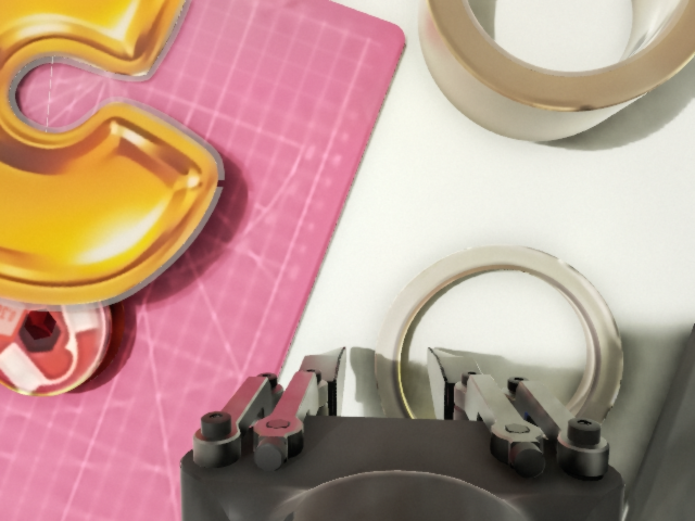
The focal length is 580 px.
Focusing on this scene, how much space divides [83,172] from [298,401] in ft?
0.51

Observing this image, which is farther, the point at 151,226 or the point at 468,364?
the point at 151,226

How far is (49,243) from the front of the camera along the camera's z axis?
0.23 meters

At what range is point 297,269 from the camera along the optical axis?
243mm

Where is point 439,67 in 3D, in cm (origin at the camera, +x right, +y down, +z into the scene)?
(3.5, -7.4, 22.1)

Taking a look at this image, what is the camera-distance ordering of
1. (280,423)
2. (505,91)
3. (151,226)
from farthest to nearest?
(151,226) → (505,91) → (280,423)

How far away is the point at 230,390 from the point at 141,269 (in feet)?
0.21

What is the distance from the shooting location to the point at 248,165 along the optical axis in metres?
0.24

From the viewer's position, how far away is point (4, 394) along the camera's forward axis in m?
0.25

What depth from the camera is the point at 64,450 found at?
24.9cm

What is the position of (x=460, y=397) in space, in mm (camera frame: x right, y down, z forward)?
(33, 40, 167)

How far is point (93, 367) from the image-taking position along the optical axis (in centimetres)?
23.3

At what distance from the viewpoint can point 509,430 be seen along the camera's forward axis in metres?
0.12

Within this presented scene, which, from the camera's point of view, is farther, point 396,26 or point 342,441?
point 396,26

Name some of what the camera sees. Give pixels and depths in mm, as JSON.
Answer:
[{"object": "brown packing tape roll", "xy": [515, 106], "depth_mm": 199}, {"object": "narrow tape roll", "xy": [591, 314], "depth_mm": 230}]

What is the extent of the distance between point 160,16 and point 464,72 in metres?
0.13

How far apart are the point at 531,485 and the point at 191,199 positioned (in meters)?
0.16

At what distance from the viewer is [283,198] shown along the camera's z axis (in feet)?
0.80
